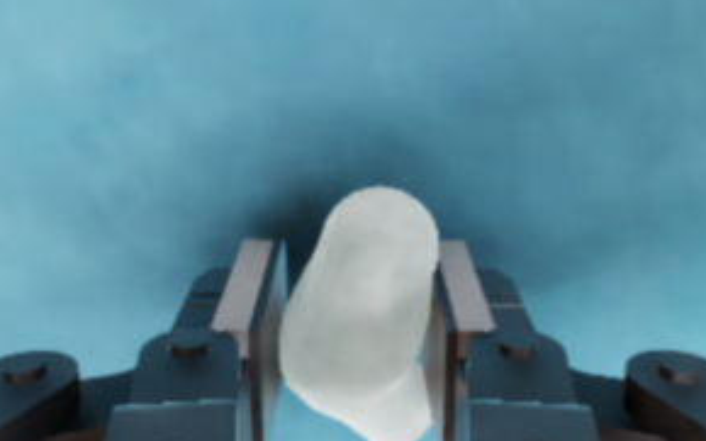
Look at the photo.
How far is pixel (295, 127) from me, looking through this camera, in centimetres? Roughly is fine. About 15 centimetres.
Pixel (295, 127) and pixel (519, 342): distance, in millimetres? About 56 millimetres.
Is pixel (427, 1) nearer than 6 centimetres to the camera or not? No.
